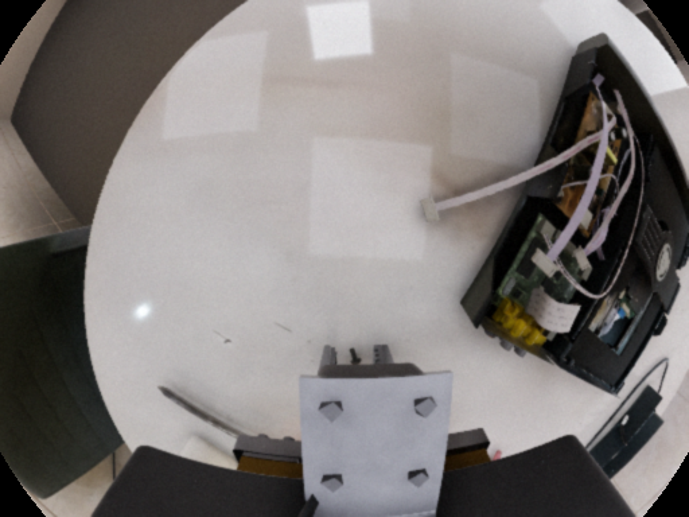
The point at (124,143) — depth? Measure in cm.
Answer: Roughly 11.4 centimetres.
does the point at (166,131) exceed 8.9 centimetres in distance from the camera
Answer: Yes.
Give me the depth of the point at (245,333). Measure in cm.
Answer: Roughly 14.5 centimetres.
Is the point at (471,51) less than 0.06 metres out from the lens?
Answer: No.
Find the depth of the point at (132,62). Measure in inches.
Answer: Roughly 26.9 inches.
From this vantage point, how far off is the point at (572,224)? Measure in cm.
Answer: Roughly 8.7 centimetres.
